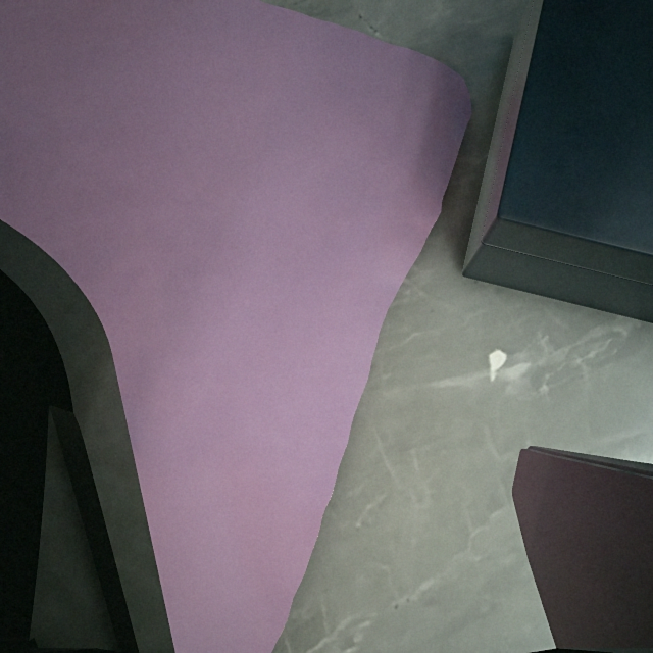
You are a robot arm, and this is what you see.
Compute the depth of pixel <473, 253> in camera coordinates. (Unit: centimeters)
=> 32.0 cm
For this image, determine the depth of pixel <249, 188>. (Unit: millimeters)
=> 349 mm
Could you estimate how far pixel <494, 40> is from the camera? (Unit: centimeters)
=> 37.2 cm
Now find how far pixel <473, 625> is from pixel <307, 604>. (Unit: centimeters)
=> 6.7 cm
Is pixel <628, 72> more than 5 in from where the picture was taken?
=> Yes
